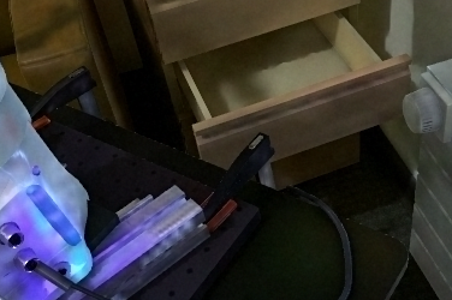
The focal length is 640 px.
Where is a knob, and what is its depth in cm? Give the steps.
Position in the image: (423, 117)
Opposite edges: (415, 91), (429, 131)
Size in the image = sqrt((429 - 415)^2 + (131 - 91)^2) = 42 px
Actual size ≈ 6.0 cm
Depth = focal length * actual size / size in the image = 640 * 6.0 / 42 = 91.4 cm
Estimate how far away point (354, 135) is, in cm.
145.3
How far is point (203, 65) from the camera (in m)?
1.320
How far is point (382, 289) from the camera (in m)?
0.531
